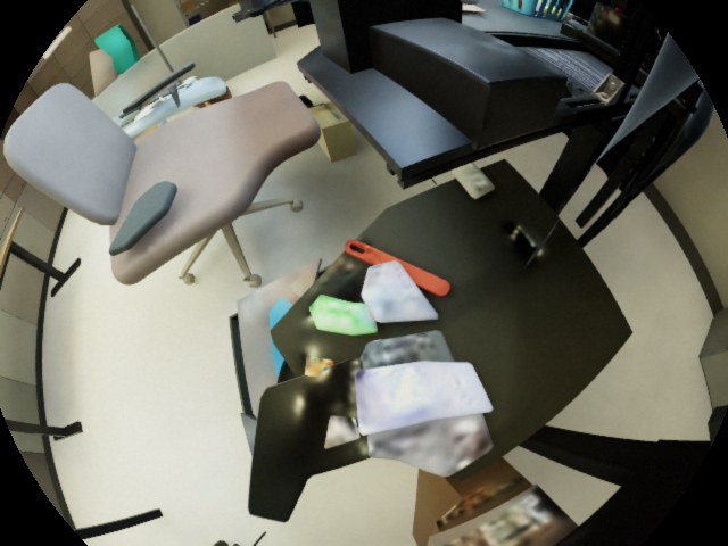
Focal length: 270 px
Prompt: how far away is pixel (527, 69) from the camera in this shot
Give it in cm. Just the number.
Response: 8.9

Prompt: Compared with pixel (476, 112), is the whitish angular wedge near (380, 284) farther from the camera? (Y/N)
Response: Y

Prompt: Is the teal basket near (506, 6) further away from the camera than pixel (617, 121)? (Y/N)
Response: Y

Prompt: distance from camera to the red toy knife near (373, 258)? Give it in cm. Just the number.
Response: 39.2

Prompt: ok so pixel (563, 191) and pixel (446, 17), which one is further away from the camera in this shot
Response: pixel (563, 191)

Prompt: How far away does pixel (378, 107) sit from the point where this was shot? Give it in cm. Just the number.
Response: 13.6

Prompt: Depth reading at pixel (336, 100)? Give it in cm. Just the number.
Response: 14.7

